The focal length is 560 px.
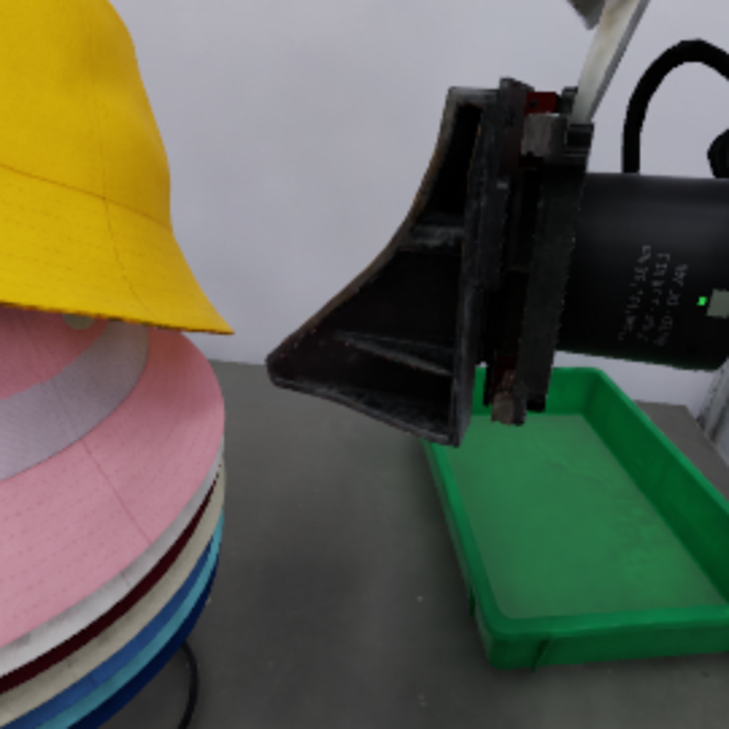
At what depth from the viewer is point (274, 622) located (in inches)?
16.57

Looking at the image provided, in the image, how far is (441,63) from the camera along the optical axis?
631 millimetres

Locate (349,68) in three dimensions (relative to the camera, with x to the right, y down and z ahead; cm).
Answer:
(-0.9, -31.1, 64.5)

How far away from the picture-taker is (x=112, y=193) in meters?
0.19

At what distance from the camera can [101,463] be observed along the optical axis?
0.20 m

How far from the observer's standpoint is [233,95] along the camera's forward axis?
67.2 cm

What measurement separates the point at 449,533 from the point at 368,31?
0.52 meters

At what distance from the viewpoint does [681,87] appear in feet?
2.00

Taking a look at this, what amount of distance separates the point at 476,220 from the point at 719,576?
471 millimetres

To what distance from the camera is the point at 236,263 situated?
757 millimetres

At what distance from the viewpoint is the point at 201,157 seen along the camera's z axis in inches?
27.78

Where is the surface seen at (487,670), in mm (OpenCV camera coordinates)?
(93, 228, 386)

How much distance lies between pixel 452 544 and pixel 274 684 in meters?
0.20

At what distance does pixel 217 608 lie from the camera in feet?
1.42

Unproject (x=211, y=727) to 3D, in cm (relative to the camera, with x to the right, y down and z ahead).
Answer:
(-9.6, 23.9, 34.8)
